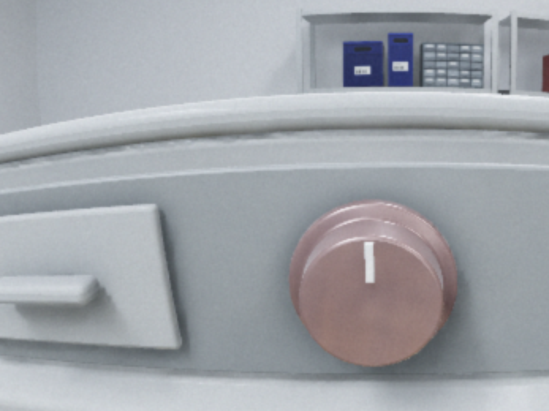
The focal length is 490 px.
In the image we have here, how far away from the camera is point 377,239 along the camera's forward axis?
11.8cm

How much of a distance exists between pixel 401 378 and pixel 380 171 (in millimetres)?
70

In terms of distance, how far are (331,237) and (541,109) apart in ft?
0.224

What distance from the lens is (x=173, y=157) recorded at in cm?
14.9

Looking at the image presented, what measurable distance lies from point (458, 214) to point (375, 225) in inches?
1.00

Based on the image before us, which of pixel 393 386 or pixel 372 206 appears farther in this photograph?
pixel 393 386

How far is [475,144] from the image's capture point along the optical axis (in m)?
0.127

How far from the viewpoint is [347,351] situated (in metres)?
0.128

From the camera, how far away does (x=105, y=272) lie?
0.157m

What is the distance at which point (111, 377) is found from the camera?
176 mm

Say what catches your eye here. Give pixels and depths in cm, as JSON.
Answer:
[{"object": "washing machine soap drawer", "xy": [34, 290], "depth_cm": 15.3}, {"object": "washing machine dial", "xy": [358, 264], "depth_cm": 12.1}]

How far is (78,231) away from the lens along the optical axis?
155 millimetres

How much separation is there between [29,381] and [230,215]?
119 millimetres

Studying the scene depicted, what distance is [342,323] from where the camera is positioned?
4.95 inches

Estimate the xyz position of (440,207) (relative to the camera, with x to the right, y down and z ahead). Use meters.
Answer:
(0.046, 0.000, 0.131)

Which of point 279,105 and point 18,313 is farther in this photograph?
point 18,313

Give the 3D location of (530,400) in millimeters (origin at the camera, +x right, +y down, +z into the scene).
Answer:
(82, 63, 133)
